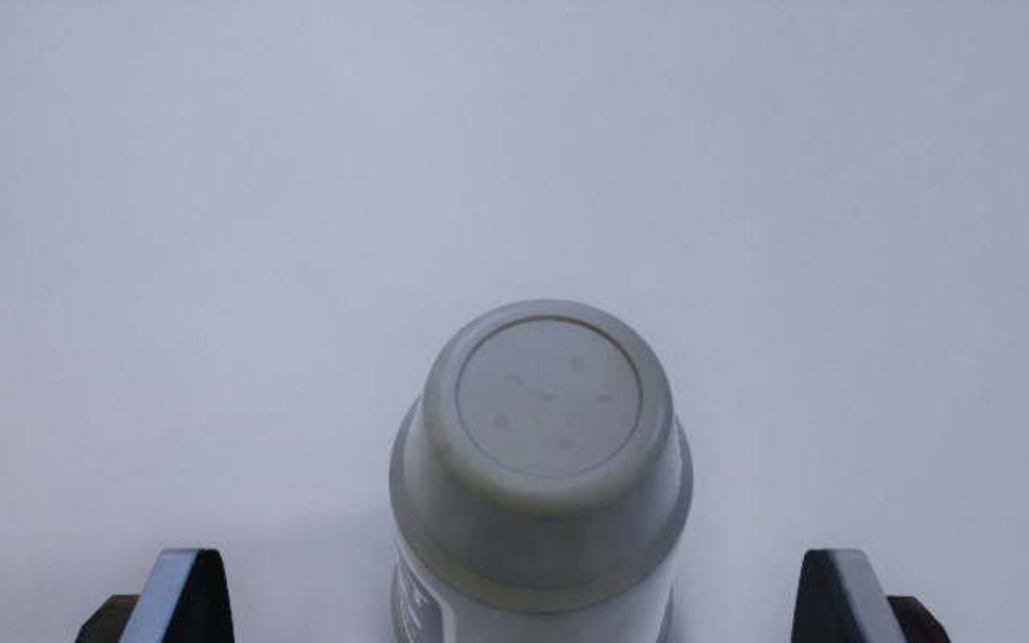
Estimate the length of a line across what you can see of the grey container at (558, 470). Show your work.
Real span ≈ 3.8 cm
Opposite edges: (389, 470), (692, 470)
Span in pixels = 692 − 389 = 303 px
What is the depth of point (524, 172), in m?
0.23
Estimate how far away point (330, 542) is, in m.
0.19
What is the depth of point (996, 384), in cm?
20.7
